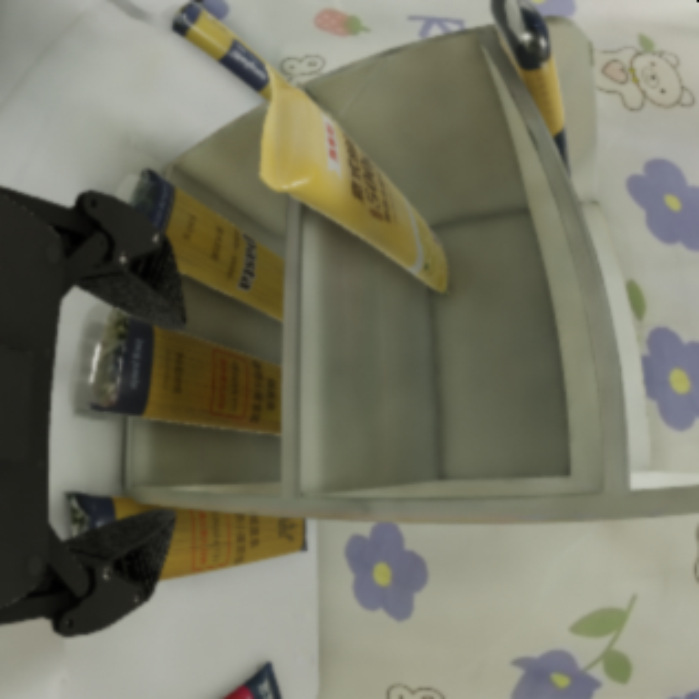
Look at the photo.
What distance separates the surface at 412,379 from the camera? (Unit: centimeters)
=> 36 centimeters
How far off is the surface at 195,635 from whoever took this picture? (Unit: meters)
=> 0.27 meters
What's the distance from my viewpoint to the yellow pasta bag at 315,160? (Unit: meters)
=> 0.20 meters
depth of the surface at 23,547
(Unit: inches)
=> 2 inches
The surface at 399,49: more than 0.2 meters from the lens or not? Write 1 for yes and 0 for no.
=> 1
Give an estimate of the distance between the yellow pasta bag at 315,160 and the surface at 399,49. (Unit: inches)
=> 6 inches
